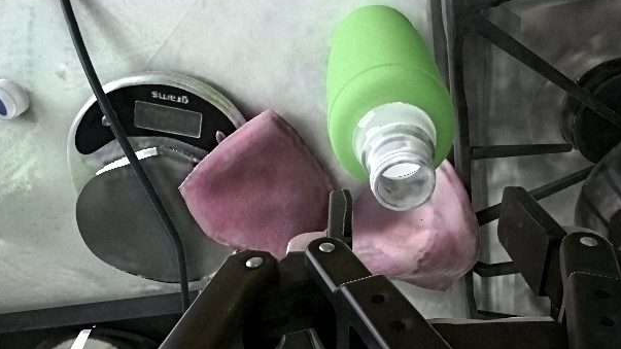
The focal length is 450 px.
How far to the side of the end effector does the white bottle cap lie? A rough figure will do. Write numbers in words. left: twelve inches
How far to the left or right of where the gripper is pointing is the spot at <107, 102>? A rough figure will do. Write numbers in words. left: eight inches
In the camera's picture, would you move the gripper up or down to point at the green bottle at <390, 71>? up
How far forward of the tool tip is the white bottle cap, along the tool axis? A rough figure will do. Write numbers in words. eight inches
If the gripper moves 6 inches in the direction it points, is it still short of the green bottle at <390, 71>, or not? no
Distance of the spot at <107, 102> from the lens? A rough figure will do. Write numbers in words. thirteen inches
